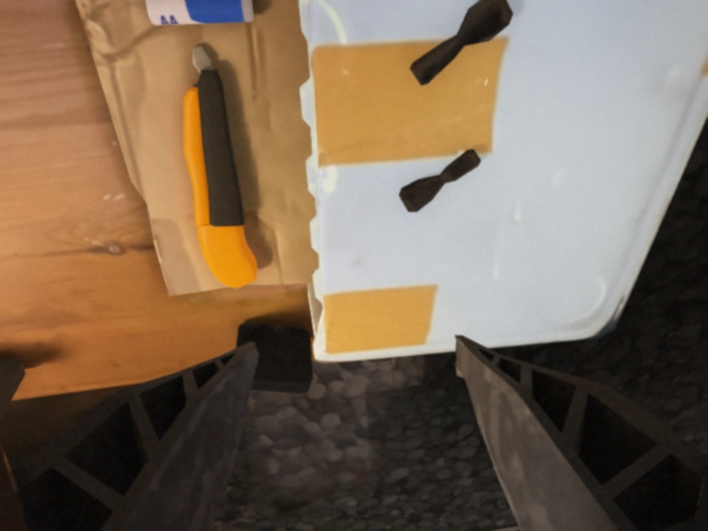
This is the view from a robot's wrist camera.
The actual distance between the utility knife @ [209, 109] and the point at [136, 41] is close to 46 millimetres.
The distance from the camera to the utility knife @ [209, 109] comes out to 261 millimetres.
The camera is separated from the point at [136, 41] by 243 millimetres.
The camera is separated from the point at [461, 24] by 188 millimetres.
